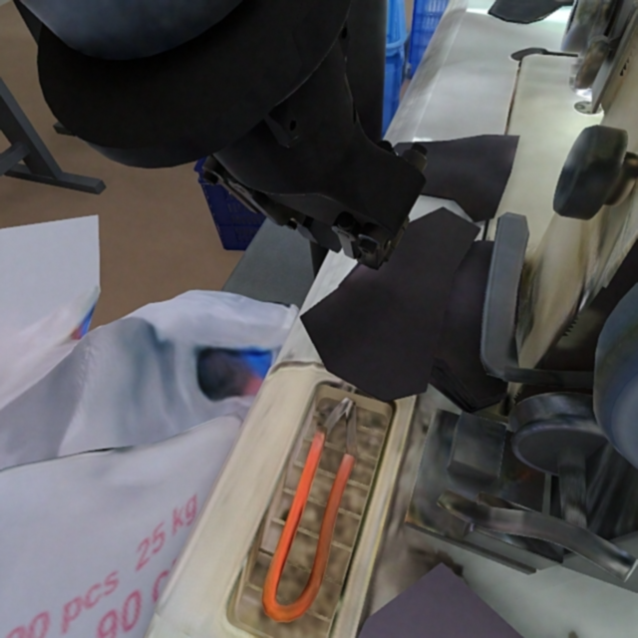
**Which one is farther, camera-wise: the spot at pixel (540, 398) or the spot at pixel (307, 123)? Tell me briefly.**
The spot at pixel (540, 398) is further away.

**Need depth of the orange thread snips near (287, 615) from the camera. Tell me briefly.**
Roughly 19.3 centimeters.

**i need the depth for the sewing machine mechanism near (486, 482)
Tell me briefly.**
About 21.4 centimeters from the camera.

**So how far away from us is the grey flat bar near (493, 344) in this picture? Tell me briefly.**
Maybe 22.2 centimeters.

**Tell me how far into the scene the spot at pixel (181, 519) sits, measured from the camera. Tell me briefly.**
That's 26.1 centimeters.

**Is the spot at pixel (220, 30) nearer the camera than the spot at pixel (330, 91) is? True or false?**
true

**Which one's further back, the spot at pixel (519, 230) or the spot at pixel (519, 119)? Tell me briefly.**
It's the spot at pixel (519, 119).

